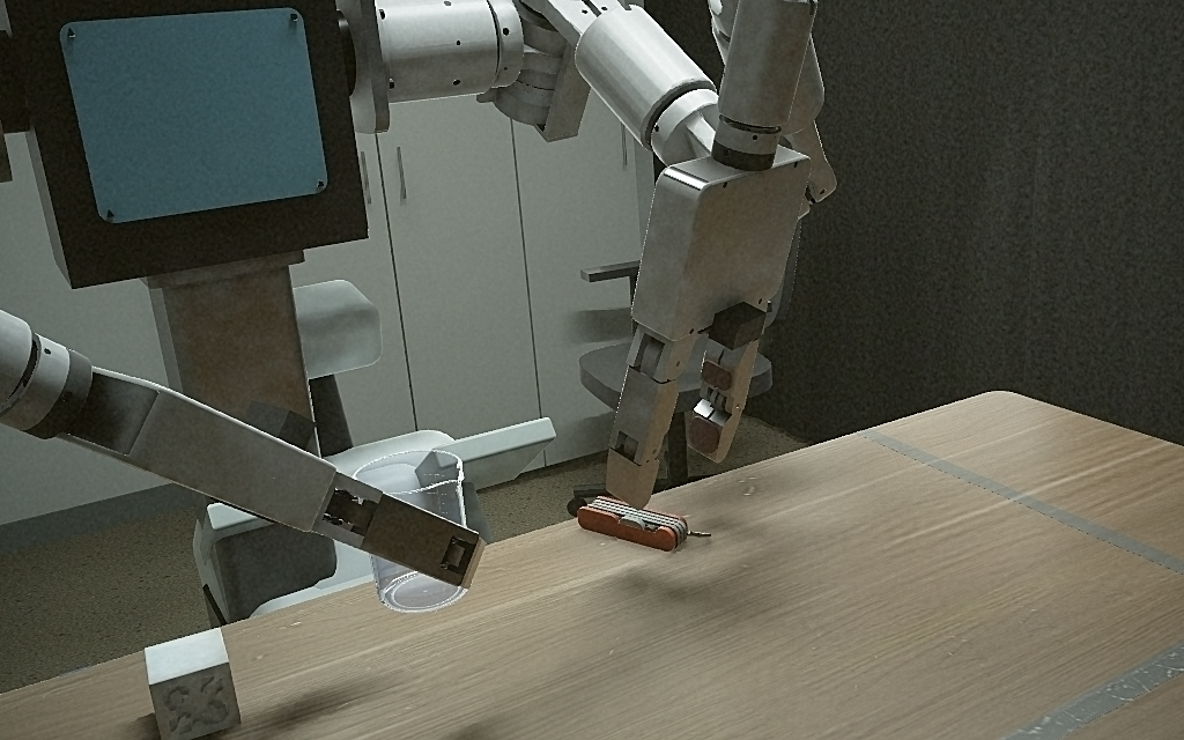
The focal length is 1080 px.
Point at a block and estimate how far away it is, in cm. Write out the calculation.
Location: (177, 686)
Edges: (179, 638), (203, 735)
Apparent span = √((203 - 179)² + (735 - 638)²) = 100 px
Actual span ≈ 7.2 cm
Depth = focal length × actual span / apparent span = 1080 × 7.2 / 100 = 77.8 cm
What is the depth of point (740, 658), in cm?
79.5
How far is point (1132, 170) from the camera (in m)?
2.313
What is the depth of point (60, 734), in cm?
77.1
